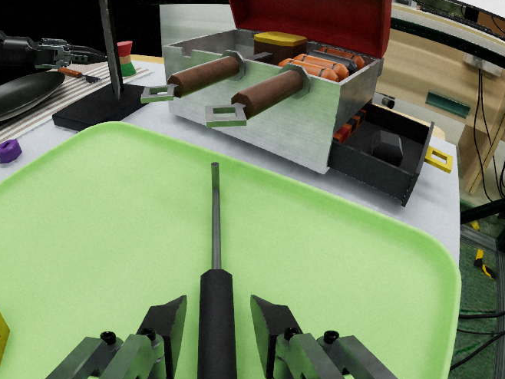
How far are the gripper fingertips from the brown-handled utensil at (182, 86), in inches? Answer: 5.8 inches
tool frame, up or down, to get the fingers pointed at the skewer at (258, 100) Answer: up
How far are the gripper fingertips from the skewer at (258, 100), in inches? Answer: 4.7 inches
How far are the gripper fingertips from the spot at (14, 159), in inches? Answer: 11.7 inches
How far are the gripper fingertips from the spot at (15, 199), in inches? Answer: 8.5 inches
